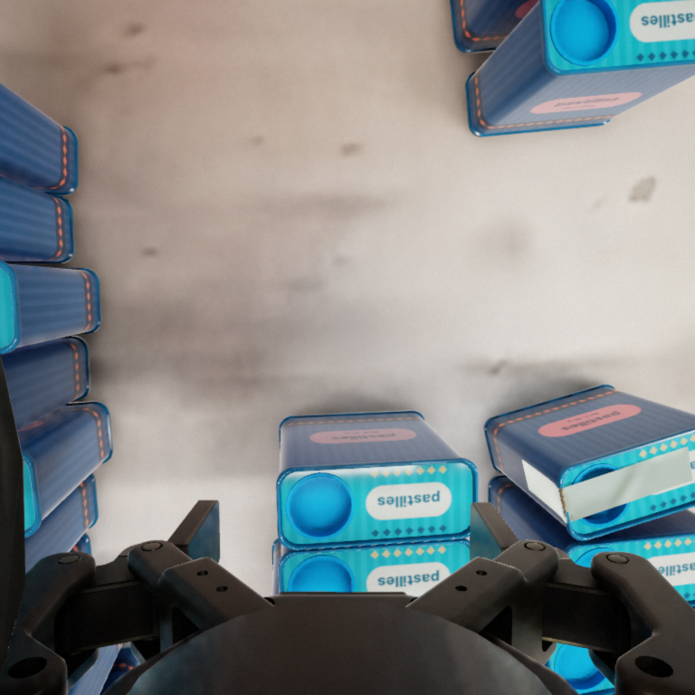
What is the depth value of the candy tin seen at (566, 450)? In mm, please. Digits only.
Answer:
255
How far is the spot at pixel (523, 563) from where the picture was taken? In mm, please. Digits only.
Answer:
136
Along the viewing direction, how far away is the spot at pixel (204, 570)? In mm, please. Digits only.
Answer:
124
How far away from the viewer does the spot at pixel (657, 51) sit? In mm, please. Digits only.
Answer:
221
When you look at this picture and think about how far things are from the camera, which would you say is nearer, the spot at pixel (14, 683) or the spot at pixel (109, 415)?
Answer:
spot at pixel (14, 683)
